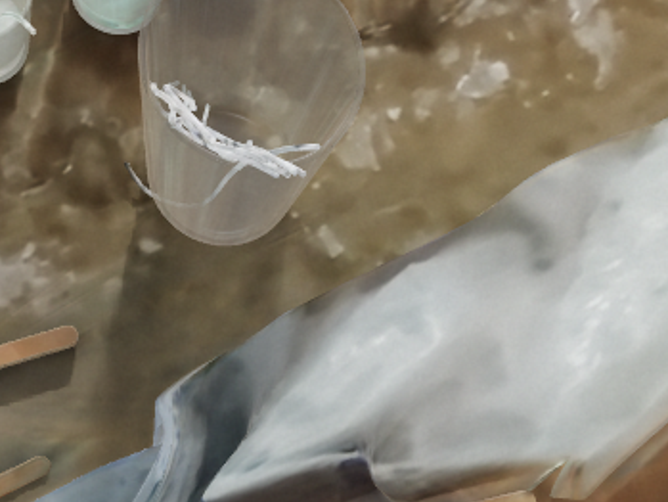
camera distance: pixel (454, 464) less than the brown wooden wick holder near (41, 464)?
yes
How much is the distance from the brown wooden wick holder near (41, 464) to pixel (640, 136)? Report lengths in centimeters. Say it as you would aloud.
thirty-five centimetres
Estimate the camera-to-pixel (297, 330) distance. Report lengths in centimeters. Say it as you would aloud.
forty-five centimetres
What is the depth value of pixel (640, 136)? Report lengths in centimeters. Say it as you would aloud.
fifty centimetres
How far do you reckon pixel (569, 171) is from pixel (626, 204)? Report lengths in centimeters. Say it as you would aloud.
three centimetres
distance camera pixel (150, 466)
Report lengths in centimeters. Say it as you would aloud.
fifty-two centimetres
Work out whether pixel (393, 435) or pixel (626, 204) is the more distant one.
pixel (626, 204)
